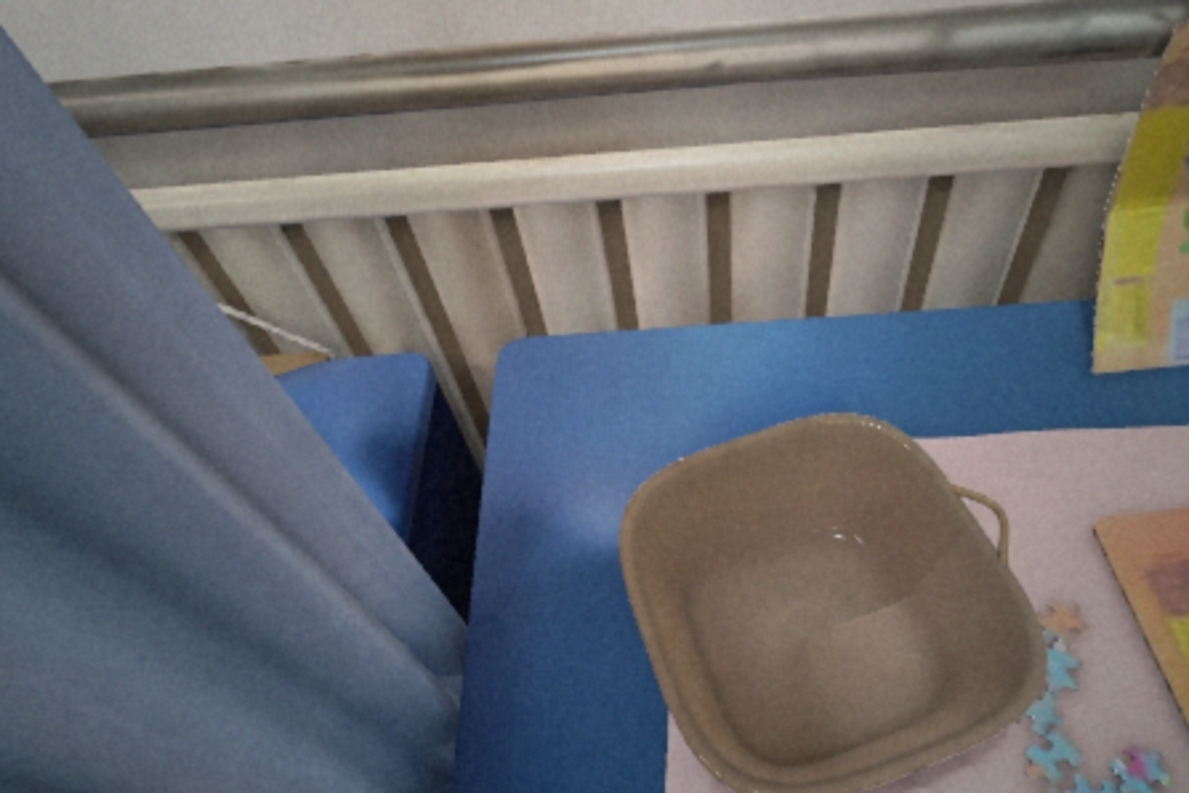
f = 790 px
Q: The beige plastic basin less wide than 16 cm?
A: no
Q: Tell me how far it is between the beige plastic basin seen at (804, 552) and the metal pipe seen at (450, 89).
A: roughly 39 cm
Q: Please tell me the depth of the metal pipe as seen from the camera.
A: roughly 51 cm
